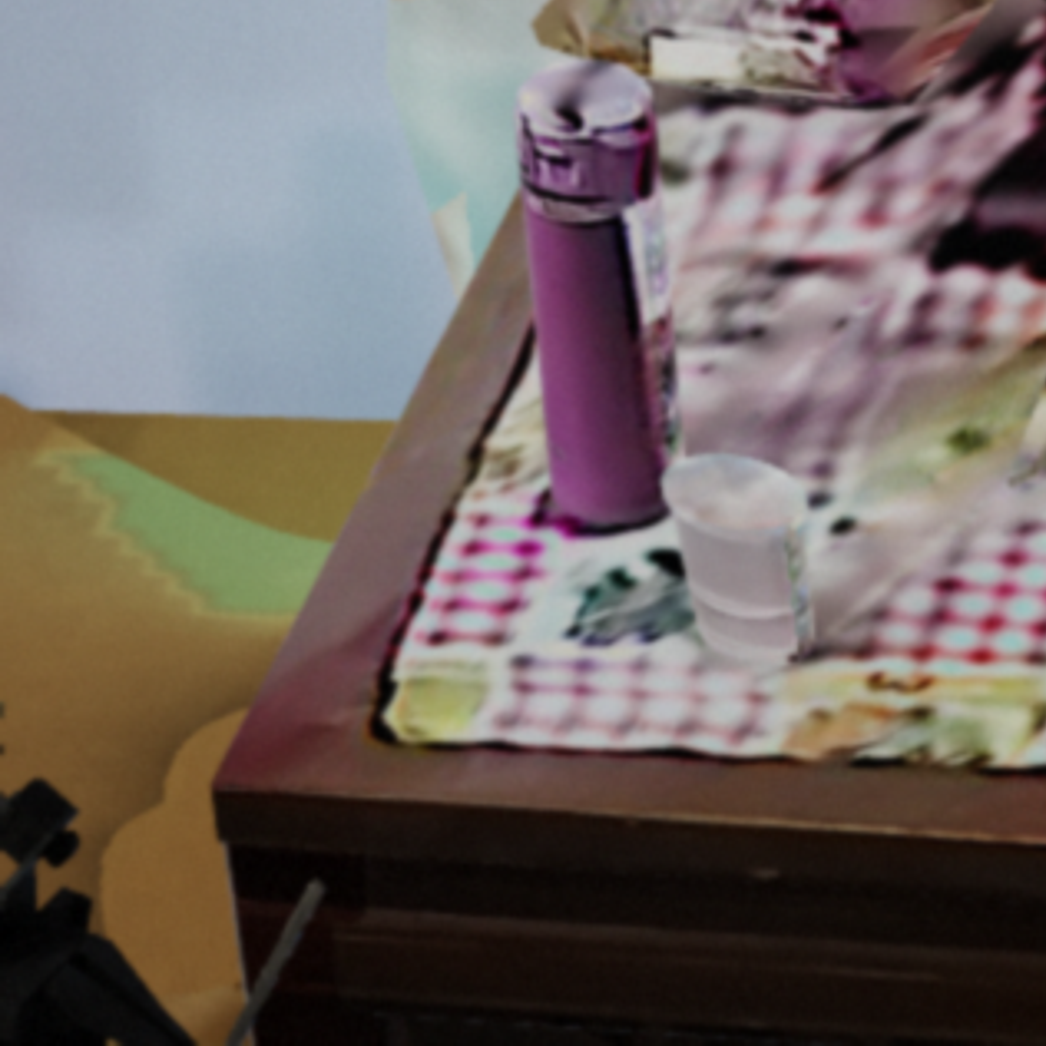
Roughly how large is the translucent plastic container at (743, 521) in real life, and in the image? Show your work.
Physical size ≈ 9.7 cm
Edges: (732, 453), (743, 661)
Apparent size = √((743 − 732)² + (661 − 453)²) = 208 px
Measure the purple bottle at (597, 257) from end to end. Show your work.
Physical size ≈ 23.1 cm
Edges: (579, 60), (623, 522)
Apparent size = √((623 − 579)² + (522 − 60)²) = 464 px
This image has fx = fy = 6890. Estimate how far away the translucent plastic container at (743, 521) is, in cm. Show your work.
Distance = focal length × physical size / apparent size = 6890 × 9.7 / 208 = 321.3 cm
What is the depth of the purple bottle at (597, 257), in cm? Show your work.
Distance = focal length × physical size / apparent size = 6890 × 23.1 / 464 = 343.0 cm
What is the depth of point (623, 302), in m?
3.24
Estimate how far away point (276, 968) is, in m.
2.85
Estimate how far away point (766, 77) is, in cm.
359.2
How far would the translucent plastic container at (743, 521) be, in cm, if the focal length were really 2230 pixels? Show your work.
Distance = focal length × physical size / apparent size = 2230 × 9.7 / 208 = 104.0 cm
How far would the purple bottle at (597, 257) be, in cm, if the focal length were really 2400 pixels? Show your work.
Distance = focal length × physical size / apparent size = 2400 × 23.1 / 464 = 119.5 cm
